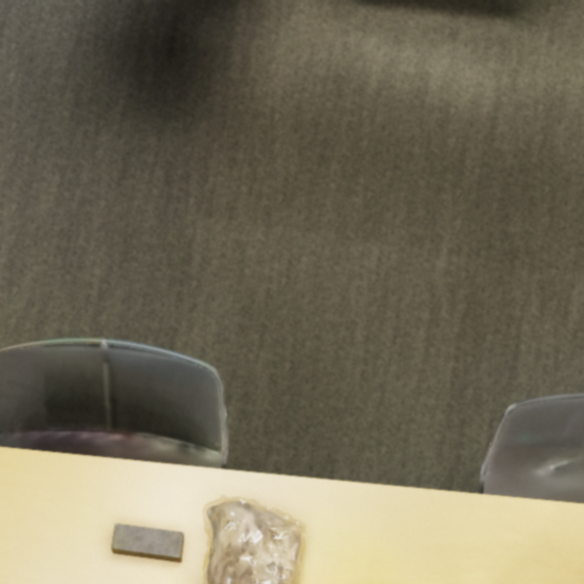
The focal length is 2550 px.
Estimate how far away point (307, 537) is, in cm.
459.2
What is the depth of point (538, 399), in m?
4.516
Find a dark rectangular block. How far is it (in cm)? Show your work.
Position in the image: (148, 547)
Edges: (112, 538), (182, 547)
Apparent size = √((182 − 112)² + (547 − 538)²) = 71 px
True size ≈ 12.7 cm
Depth = focal length × true size / apparent size = 2550 × 12.7 / 71 = 456.1 cm
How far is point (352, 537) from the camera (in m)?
4.591
